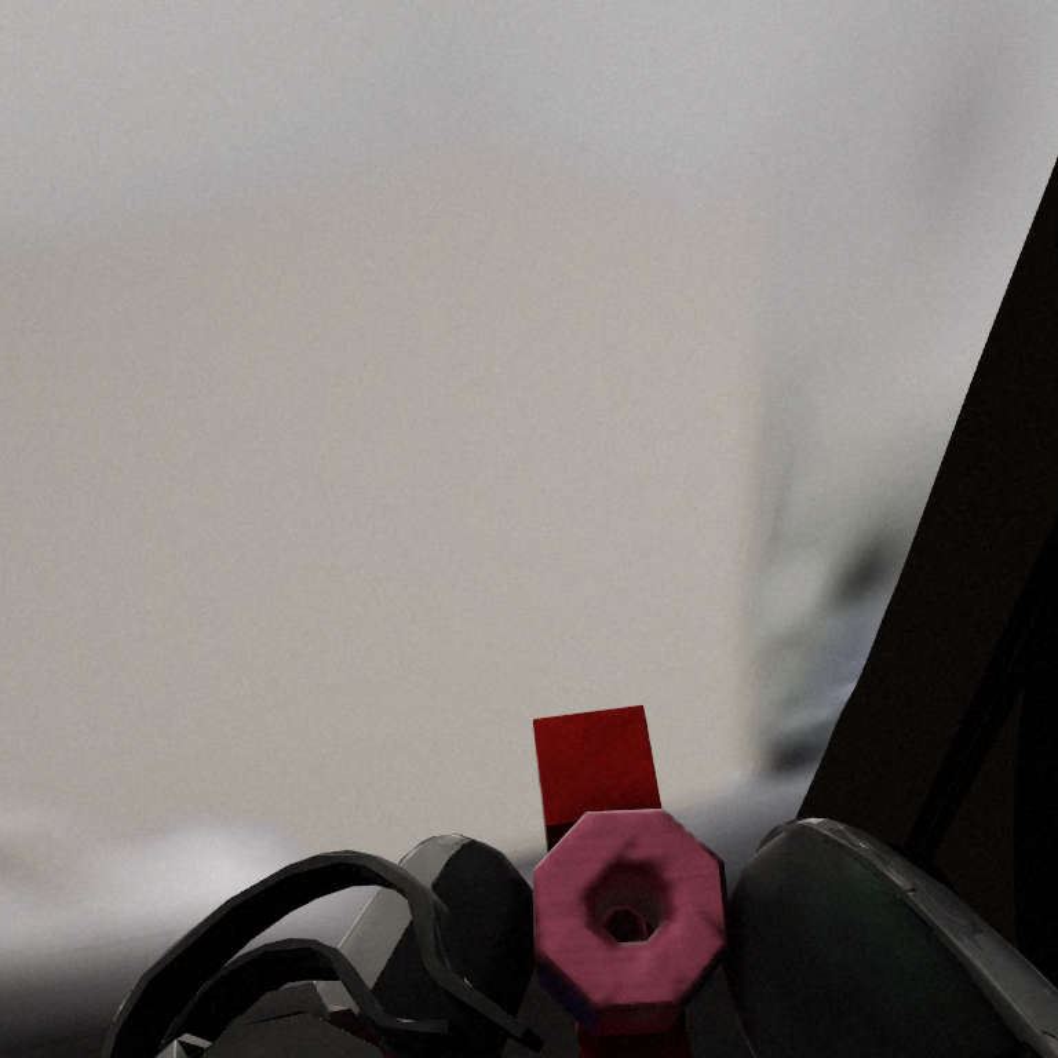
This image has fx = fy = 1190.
Q: depth from camera for the poise at <695, 930>
Reply in plain English.
A: 5 in from the camera.
Q: i wonder if the poise at <695, 930> is wider than 2 in
Yes or no?
A: no
